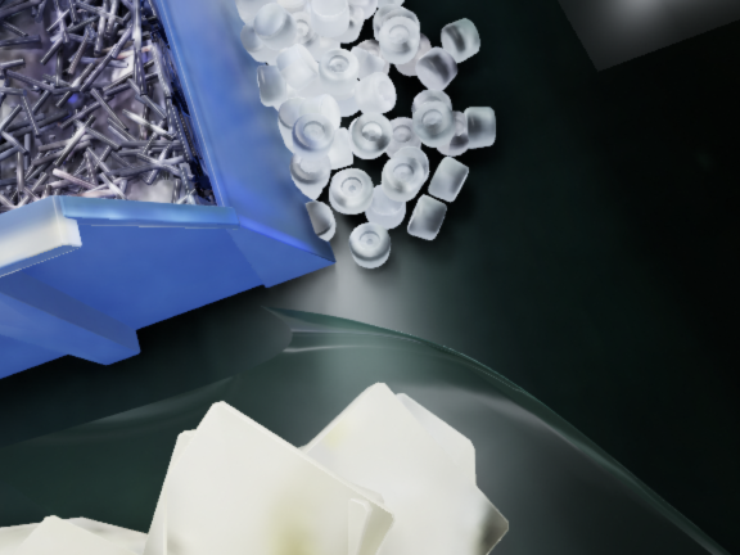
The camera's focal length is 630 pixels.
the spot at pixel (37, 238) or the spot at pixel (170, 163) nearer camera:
the spot at pixel (37, 238)
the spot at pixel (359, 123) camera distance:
19.1 cm
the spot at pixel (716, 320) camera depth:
18.5 cm
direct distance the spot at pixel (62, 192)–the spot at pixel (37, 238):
6.8 cm
